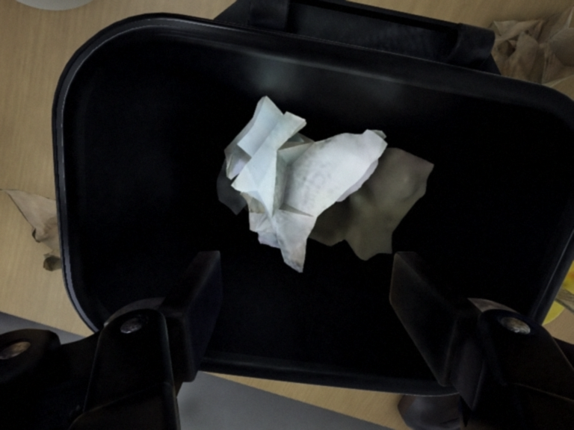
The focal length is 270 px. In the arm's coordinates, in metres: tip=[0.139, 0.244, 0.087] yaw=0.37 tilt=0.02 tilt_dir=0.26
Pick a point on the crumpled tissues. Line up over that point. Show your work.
Crumpled tissues: pixel (279, 154)
Spot straight below the gripper: (299, 232)
Gap right in the picture ≈ -0.011 m
Gap up in the picture ≈ 0.041 m
Picture right, in the arm's axes = (cos(yaw), sin(yaw)) = (cos(0.37), sin(0.37)) = (0.932, 0.362)
Picture up, in the arm's axes = (-sin(yaw), cos(yaw)) = (-0.362, 0.932)
Move = gap right × picture right + gap up × picture up = -0.011 × (0.932, 0.362) + 0.041 × (-0.362, 0.932) = (-0.025, 0.034) m
Target = tip + move = (0.139, 0.244) + (-0.025, 0.034) = (0.114, 0.278) m
Distance to move = √((-0.025)² + 0.034²) = 0.042 m
Lined up before moving (within 0.02 m)? 0.042 ≥ 0.02, so no
